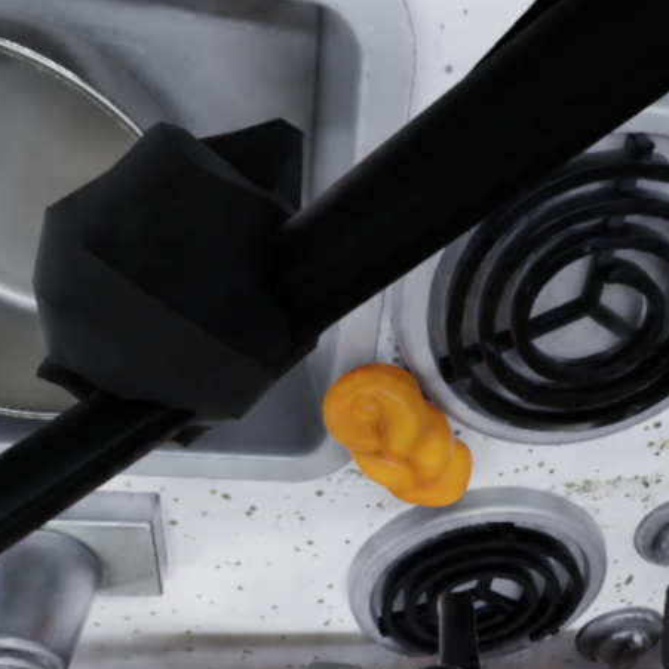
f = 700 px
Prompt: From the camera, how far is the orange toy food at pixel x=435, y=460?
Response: Maybe 26.5 cm.

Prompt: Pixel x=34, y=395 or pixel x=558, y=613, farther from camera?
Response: pixel x=558, y=613

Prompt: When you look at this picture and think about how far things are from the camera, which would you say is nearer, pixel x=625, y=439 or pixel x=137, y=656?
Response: Going with pixel x=625, y=439.

